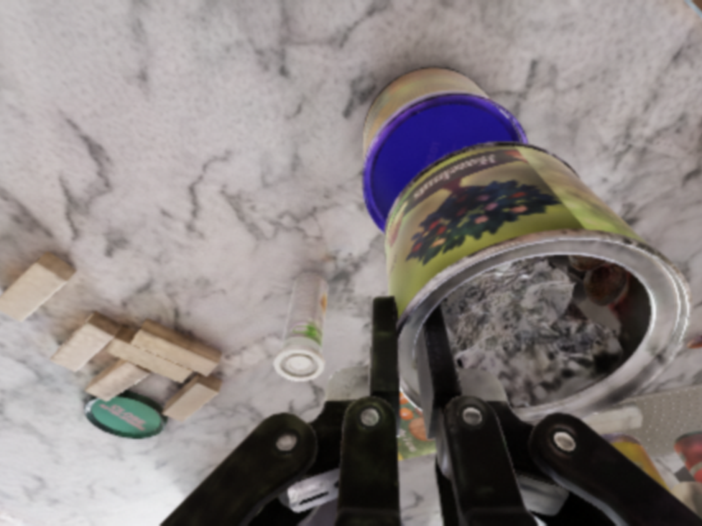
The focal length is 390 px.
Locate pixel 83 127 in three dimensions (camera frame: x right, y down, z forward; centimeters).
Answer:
(-17.3, -8.8, 25.9)

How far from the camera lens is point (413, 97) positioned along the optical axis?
18.8 cm

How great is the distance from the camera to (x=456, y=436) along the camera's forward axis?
0.08 meters

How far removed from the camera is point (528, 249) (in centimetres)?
9.5

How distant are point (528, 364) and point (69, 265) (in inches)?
13.75

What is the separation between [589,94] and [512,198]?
18.7cm

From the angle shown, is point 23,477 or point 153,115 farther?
point 23,477

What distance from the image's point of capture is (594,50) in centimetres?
22.3

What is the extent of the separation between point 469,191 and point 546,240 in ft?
0.11

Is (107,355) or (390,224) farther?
(107,355)

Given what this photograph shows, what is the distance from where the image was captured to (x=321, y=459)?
0.09 metres

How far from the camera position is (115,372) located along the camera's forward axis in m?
0.39

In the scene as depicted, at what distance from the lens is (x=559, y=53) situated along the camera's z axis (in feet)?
0.73

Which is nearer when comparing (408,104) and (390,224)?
(390,224)

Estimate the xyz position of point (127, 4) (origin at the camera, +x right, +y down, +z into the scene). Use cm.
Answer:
(-12.2, -14.2, 21.8)

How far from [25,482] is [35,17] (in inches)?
24.38

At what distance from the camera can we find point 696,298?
33.4cm
